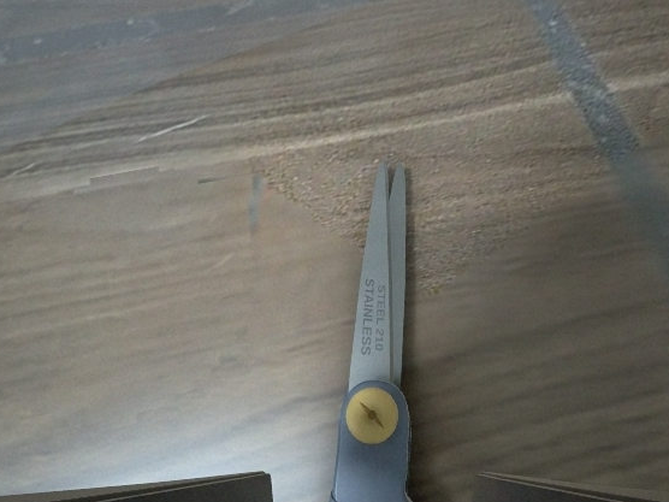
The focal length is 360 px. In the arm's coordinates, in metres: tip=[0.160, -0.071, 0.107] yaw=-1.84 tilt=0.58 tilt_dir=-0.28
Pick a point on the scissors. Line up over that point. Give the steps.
Scissors: at (357, 462)
Where the gripper would land: (373, 467)
Offset right in the picture: about -0.005 m
Offset up in the picture: about 0.002 m
Picture right, in the arm's axes = (cos(yaw), sin(yaw)) = (cos(-1.84), sin(-1.84)) = (-0.266, -0.964)
Picture up, in the arm's axes = (-sin(yaw), cos(yaw)) = (0.964, -0.266)
Move = offset right * picture right + offset up * picture up = -0.005 * (-0.266, -0.964) + 0.002 * (0.964, -0.266) = (0.003, 0.004) m
Goal = tip + move = (0.160, -0.071) + (0.003, 0.004) = (0.163, -0.067) m
Length of the move = sqrt(0.003^2 + 0.004^2) = 0.005 m
Lined up to begin with (within 0.02 m)? 0.005 < 0.02, so yes
